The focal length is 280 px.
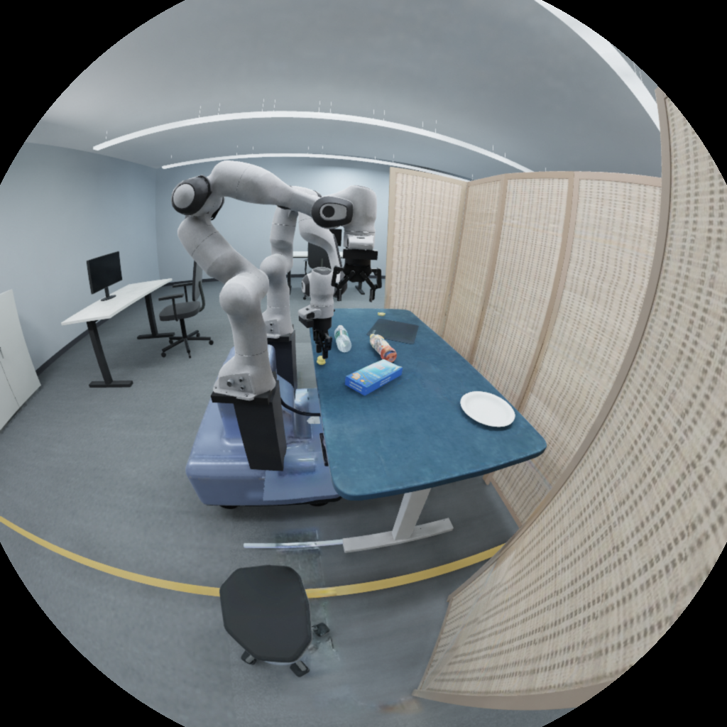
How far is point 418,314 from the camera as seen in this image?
6.537ft

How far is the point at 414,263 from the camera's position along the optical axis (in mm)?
1803

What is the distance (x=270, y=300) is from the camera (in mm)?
1234

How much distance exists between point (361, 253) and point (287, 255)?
0.653m

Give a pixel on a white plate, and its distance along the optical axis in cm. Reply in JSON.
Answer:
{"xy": [483, 412], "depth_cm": 90.0}

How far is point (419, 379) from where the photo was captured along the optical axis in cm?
107.8

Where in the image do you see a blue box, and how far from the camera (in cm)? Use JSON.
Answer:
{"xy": [371, 380], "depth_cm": 97.5}

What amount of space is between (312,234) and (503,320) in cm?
104.8

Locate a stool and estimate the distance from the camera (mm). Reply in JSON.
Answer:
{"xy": [271, 605], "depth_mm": 510}

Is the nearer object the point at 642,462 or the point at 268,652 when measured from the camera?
the point at 642,462

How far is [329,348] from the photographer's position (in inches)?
41.41

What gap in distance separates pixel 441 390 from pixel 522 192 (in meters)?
1.077

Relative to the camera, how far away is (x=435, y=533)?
1178 millimetres

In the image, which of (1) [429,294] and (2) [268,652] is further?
(1) [429,294]

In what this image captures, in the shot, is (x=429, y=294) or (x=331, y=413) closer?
(x=331, y=413)

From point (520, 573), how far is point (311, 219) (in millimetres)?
1284

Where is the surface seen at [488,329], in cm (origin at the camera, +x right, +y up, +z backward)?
(71.3, 19.7, -148.2)

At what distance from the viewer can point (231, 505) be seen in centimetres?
109.7

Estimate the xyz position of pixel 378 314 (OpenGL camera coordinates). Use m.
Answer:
(0.092, 0.311, -1.742)

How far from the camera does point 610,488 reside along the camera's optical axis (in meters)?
0.295
